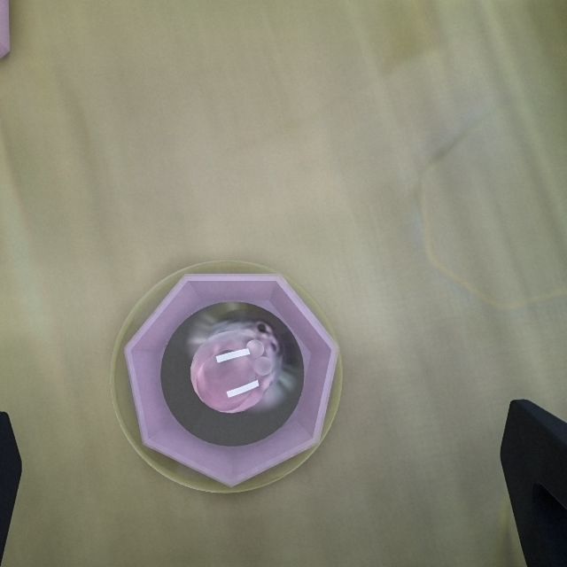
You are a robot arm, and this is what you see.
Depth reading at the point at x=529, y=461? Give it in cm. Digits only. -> 11.0
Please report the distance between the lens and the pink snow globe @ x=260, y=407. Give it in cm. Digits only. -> 10.7
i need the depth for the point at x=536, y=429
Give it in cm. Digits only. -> 10.7
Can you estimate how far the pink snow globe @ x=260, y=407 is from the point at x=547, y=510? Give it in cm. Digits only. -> 5.0
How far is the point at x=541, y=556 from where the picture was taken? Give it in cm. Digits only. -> 10.7
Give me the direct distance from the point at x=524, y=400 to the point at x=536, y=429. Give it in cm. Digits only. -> 1.0
